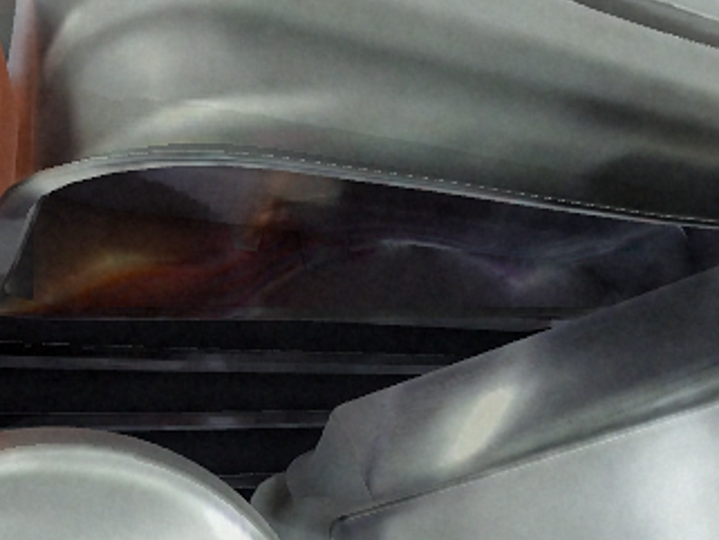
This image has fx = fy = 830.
Query: What's the depth of the point at 97,119 in this frame?
A. 160 mm
B. 87 mm
Result: A. 160 mm
Query: Next, the distance between the loaf tin at 462,404 and the point at 328,373.
A. 73 mm
B. 158 mm
C. 342 mm
Result: B. 158 mm
Query: Could you figure out which of the loaf tin at 462,404 and the point at 135,32 is farther away?
A. the point at 135,32
B. the loaf tin at 462,404
Result: B. the loaf tin at 462,404
Query: Is it the case that the point at 238,231 lies farther from the camera than the point at 328,373?
A. Yes
B. No
Result: B. No
Query: hey which is further back, the point at 601,57 or the point at 314,104
A. the point at 314,104
B. the point at 601,57
Result: B. the point at 601,57
Query: So how far away from us is the point at 471,411 in this picture?
A. 174 mm
B. 245 mm
C. 344 mm
D. 124 mm
Result: B. 245 mm
